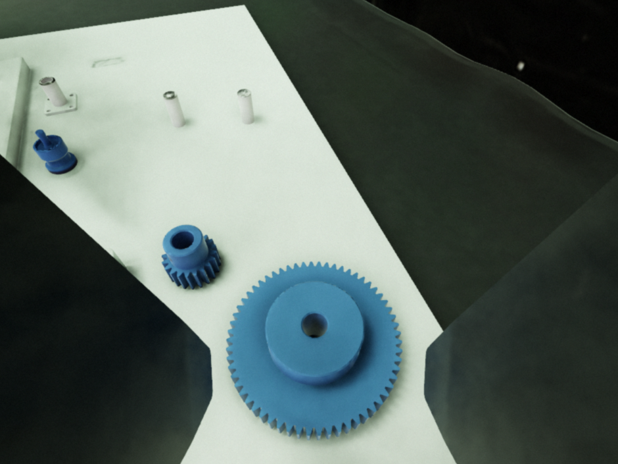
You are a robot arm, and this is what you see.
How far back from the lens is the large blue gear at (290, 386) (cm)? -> I'd say 12.2 cm.
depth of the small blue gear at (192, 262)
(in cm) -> Looks like 14.5 cm.
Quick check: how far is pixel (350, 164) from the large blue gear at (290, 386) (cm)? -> My estimate is 12.6 cm.
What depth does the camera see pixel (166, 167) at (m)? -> 0.196 m from the camera.
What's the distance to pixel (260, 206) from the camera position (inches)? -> 7.1 in from the camera.
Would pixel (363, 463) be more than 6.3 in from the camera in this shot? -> No.
